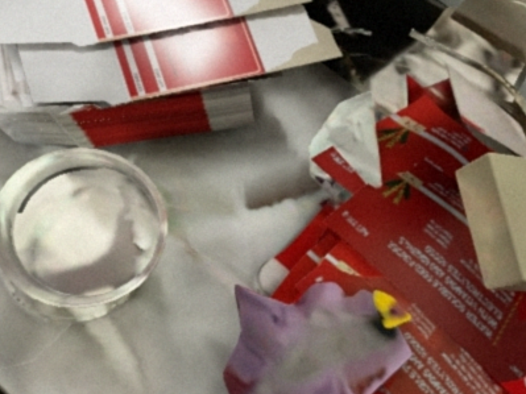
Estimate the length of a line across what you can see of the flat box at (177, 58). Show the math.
Physical size: about 20.2 cm
Edge pixels: (26, 80), (331, 36)
Size in the image = sqrt((331 - 26)^2 + (80 - 36)^2) = 308 px
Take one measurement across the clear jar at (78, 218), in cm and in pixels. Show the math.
Physical size: about 9.1 cm
Edge pixels: (78, 147), (78, 308)
Size in the image = 308 - 147 = 161 px
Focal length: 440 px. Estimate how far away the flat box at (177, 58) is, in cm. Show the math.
Depth = focal length * physical size / size in the image = 440 * 20.2 / 308 = 28.9 cm
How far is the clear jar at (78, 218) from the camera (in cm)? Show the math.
Depth = focal length * physical size / size in the image = 440 * 9.1 / 161 = 24.9 cm
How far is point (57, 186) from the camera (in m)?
0.257
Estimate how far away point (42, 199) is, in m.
0.253
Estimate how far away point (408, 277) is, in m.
0.304
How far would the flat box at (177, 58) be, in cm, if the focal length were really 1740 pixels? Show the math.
Depth = focal length * physical size / size in the image = 1740 * 20.2 / 308 = 114.1 cm
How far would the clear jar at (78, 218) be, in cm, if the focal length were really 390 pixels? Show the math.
Depth = focal length * physical size / size in the image = 390 * 9.1 / 161 = 22.0 cm
